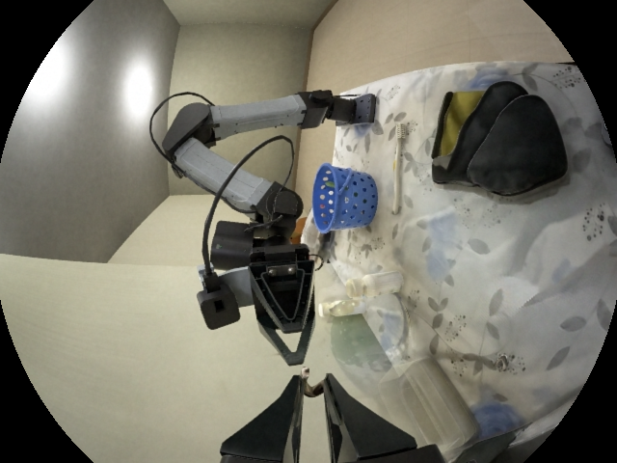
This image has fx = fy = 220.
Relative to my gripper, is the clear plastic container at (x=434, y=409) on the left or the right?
right
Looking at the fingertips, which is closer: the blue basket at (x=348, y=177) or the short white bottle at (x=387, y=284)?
short white bottle
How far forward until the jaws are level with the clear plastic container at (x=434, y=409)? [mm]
59
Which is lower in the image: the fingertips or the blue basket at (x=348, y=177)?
the fingertips
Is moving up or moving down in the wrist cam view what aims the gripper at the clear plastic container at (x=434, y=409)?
down
